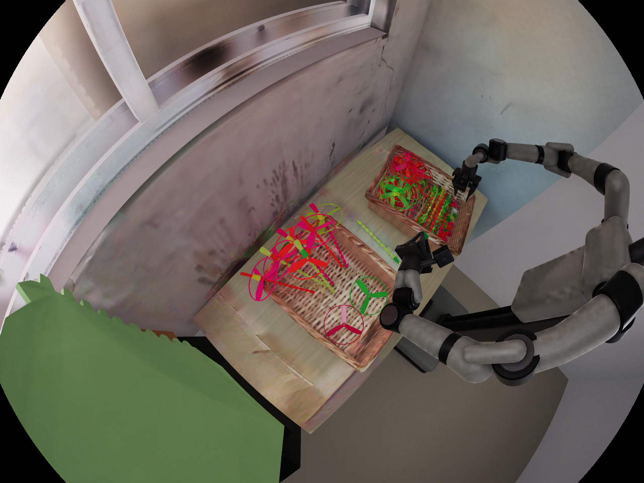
How far does the pink propeller ring located at (337, 327) lie from the point of view of this shot? Use mm.
719 millimetres.

How far away from the viewer does point (167, 439) sit? Use mm.
217 millimetres.

From where the camera is, is point (557, 275) the more distant one compared to point (364, 277)? (yes/no)
No.

